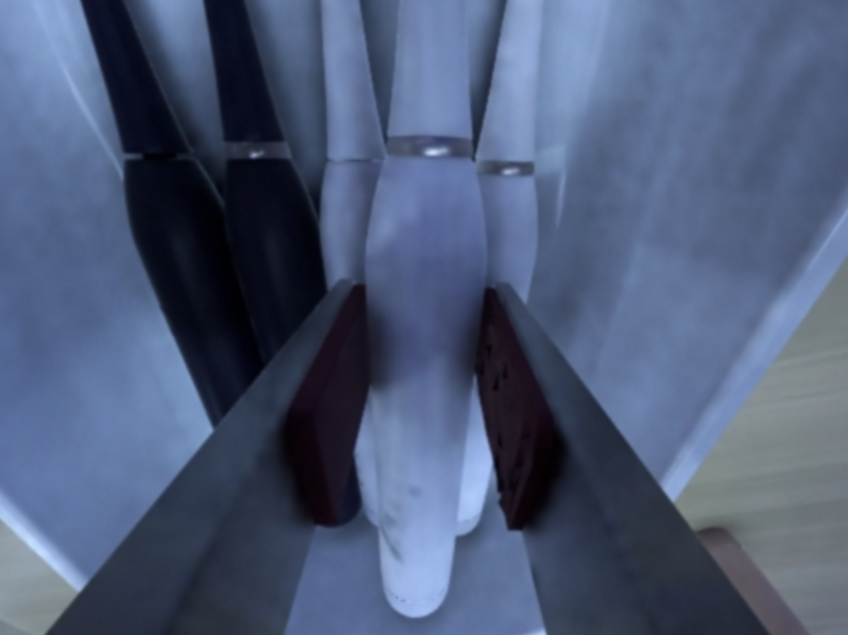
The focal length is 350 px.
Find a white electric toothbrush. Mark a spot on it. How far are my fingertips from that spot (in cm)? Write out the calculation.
Where the fingertips would meet: pixel (423, 328), depth ≈ 7.9 cm
White electric toothbrush: pixel (447, 259), depth ≈ 5.7 cm
Ahead = object depth − fingertip depth = 5.7 − 7.9 = -2.2 cm
Right of the fingertips ≈ 0.4 cm
Down from the fingertips ≈ -0.9 cm
Total distance = √(ahead² + right² + down²) = √((-2.2)² + 0.4² + (-0.9)²) = 2.4 cm
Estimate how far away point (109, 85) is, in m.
0.07
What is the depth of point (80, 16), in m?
0.08
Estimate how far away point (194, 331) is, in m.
0.09
